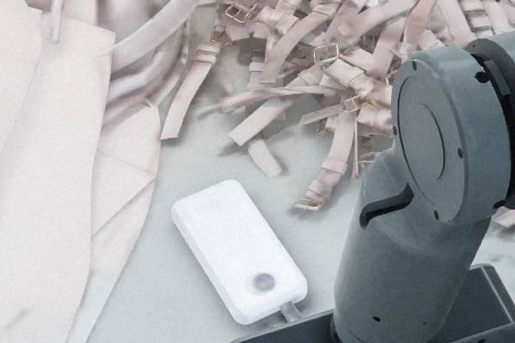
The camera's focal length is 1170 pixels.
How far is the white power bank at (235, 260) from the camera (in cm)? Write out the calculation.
True size ≈ 7.3 cm
Edge pixels: (208, 278), (276, 236)
Apparent size = √((276 - 208)² + (278 - 236)²) = 80 px
Distance from the camera = focal length · true size / apparent size = 1170 · 7.3 / 80 = 106.8 cm
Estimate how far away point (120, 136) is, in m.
1.182
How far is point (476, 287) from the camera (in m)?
0.586
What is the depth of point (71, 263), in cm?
107.4
